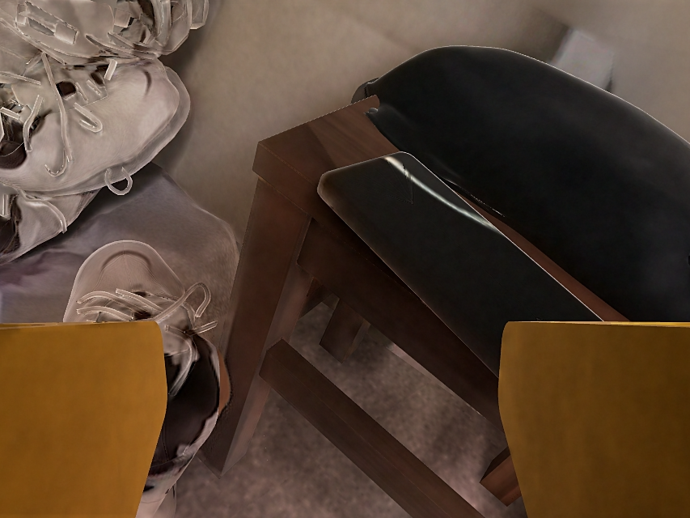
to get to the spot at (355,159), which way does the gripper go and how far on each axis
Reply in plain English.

1.1 cm right, 0.1 cm up and 26.8 cm forward in the hand's frame.

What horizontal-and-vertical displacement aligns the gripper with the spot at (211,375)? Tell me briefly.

10.1 cm left and 17.3 cm down in the tool frame.

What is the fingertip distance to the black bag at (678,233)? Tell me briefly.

Roughly 29.2 cm.

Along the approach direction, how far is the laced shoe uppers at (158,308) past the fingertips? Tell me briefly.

Still 32.7 cm.

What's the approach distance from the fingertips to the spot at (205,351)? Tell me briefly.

Around 31.9 cm to go.

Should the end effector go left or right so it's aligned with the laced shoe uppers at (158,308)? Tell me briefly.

Easy: left.

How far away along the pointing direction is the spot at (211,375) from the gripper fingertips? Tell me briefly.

31.0 cm or so.

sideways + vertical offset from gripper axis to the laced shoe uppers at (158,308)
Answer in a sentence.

The alignment correction needed for the laced shoe uppers at (158,308) in gripper coordinates is 14.3 cm left and 12.3 cm down.

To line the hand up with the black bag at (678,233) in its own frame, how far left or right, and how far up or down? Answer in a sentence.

Aligning the claw with the black bag at (678,233) in gripper coordinates takes 19.0 cm right and 3.5 cm down.

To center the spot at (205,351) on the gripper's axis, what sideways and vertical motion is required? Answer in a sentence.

To center the spot at (205,351) on the tool axis, the gripper moves 10.6 cm left and 15.7 cm down.

